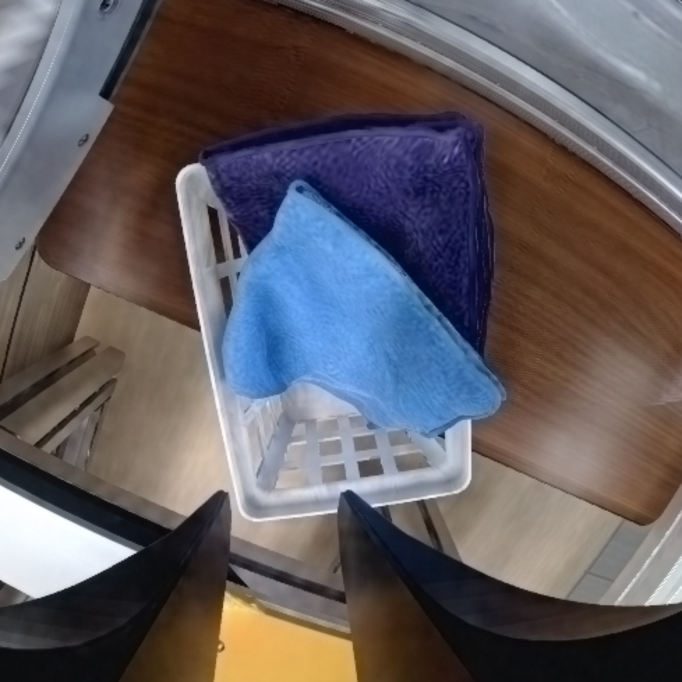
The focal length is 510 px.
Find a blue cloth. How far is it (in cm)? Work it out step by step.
Position in the image: (290, 325)
Edge pixels: (244, 264), (441, 433)
Apparent size = √((441 - 244)² + (433 - 264)²) = 260 px
Real size ≈ 9.6 cm
Distance from the camera = focal length · real size / apparent size = 510 · 9.6 / 260 = 18.8 cm
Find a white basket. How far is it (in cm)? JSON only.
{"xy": [201, 251], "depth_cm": 19.2}
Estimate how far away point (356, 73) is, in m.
0.22
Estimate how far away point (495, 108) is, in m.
0.22
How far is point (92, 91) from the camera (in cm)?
12.1
